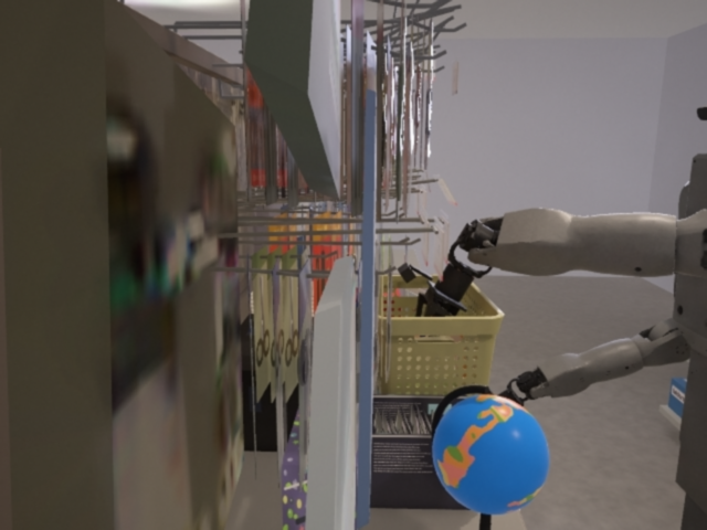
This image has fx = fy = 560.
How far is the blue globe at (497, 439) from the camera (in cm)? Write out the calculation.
Actual size: about 12.6 cm
Edges: (444, 486), (529, 413)
Size in the image = sqrt((529 - 444)^2 + (486 - 413)^2) = 112 px
Depth = focal length * actual size / size in the image = 560 * 12.6 / 112 = 63.0 cm
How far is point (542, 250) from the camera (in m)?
0.94
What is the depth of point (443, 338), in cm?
102.2
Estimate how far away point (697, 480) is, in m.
1.43
